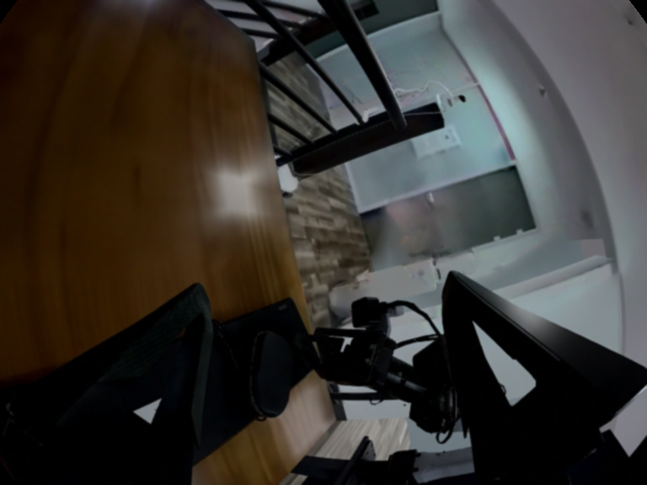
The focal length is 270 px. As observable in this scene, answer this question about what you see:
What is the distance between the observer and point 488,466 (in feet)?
0.179

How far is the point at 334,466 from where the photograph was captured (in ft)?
1.603

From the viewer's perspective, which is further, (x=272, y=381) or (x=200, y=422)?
(x=272, y=381)

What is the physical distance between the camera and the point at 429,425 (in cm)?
31.1

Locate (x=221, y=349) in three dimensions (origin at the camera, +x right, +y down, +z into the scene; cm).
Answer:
(-11.7, 12.2, 27.8)

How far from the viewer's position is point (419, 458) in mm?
407

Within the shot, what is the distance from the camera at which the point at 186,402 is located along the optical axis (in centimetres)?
7.4

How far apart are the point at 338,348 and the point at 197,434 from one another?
31.6cm

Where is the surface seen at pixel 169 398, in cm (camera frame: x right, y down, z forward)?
(-5.5, 5.6, 7.4)

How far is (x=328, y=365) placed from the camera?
352mm

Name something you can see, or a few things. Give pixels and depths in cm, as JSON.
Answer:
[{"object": "computer mouse", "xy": [275, 364], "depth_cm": 29.4}]

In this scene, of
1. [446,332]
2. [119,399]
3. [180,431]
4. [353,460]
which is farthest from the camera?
[353,460]

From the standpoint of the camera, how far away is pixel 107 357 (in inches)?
1.83

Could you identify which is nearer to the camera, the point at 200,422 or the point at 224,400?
the point at 200,422

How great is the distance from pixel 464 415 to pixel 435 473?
52.5 centimetres

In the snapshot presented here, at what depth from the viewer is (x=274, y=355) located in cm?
30.0

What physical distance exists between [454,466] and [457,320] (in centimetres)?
52.1

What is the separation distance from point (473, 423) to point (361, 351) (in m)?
0.247
